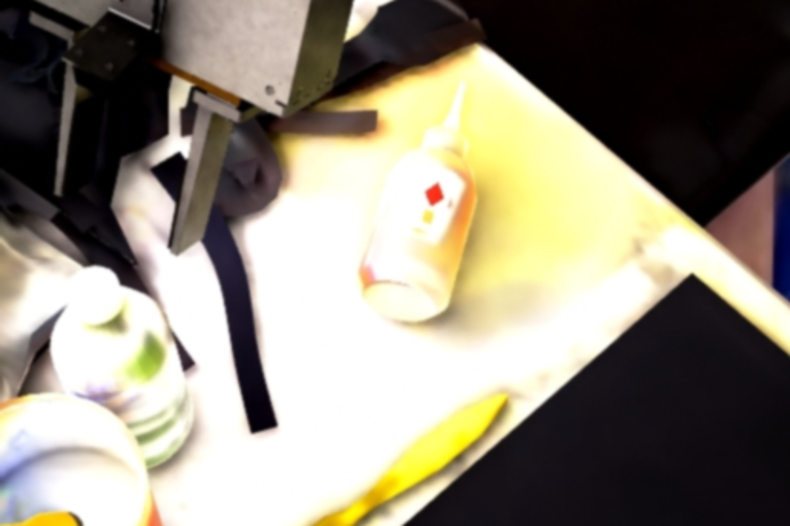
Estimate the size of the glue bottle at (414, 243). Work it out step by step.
Actual size ≈ 11.6 cm
Edges: (393, 318), (442, 148)
Apparent size = sqrt((442 - 393)^2 + (318 - 148)^2) = 177 px
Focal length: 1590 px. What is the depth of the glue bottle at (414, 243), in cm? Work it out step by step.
Depth = focal length * actual size / apparent size = 1590 * 11.6 / 177 = 104.2 cm
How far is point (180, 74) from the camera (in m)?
0.723
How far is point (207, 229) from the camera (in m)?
1.059
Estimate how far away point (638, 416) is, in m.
1.005
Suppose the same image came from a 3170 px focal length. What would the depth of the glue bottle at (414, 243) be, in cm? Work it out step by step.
Depth = focal length * actual size / apparent size = 3170 * 11.6 / 177 = 207.8 cm
